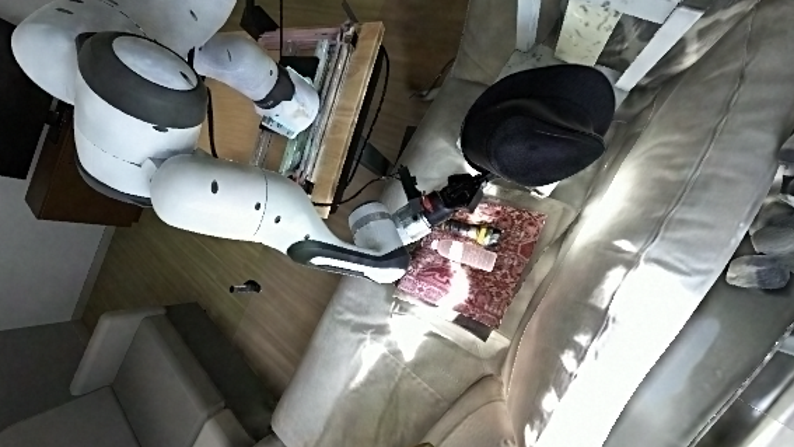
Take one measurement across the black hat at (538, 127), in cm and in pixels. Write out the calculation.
Real span: about 20.2 cm
Edges: (527, 68), (550, 183)
Span in pixels = sqrt((550 - 527)^2 + (183 - 68)^2) = 117 px
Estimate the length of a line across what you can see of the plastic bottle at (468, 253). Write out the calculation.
Real span: about 17.8 cm
Edges: (436, 243), (494, 262)
Span in pixels = sqrt((494 - 436)^2 + (262 - 243)^2) = 61 px
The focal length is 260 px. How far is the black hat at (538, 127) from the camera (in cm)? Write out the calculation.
Distance from the camera = focal length * real span / span in pixels = 260 * 20.2 / 117 = 44.9 cm
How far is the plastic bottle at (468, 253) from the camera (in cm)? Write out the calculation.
Distance from the camera = focal length * real span / span in pixels = 260 * 17.8 / 61 = 75.9 cm
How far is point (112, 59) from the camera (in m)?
0.241
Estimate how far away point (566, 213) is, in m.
0.762
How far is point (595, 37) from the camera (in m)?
0.481
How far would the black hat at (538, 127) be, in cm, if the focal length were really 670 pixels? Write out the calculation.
Distance from the camera = focal length * real span / span in pixels = 670 * 20.2 / 117 = 115.7 cm
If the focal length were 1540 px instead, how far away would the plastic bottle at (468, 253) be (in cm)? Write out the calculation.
Distance from the camera = focal length * real span / span in pixels = 1540 * 17.8 / 61 = 449.4 cm
